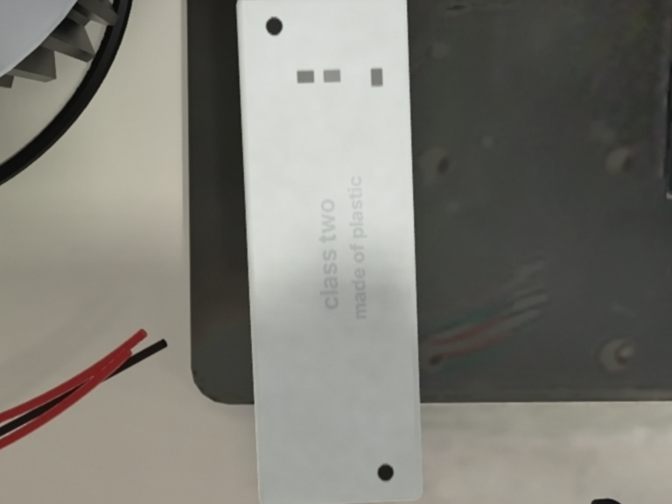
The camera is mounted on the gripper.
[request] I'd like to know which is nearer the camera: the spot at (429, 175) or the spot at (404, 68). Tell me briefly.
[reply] The spot at (404, 68), it seems.
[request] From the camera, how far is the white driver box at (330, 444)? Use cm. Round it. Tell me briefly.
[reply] Depth: 14 cm.
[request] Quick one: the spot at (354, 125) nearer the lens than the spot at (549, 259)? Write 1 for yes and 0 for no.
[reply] 1
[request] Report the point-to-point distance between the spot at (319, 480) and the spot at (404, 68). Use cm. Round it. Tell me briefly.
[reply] Estimated: 8 cm.
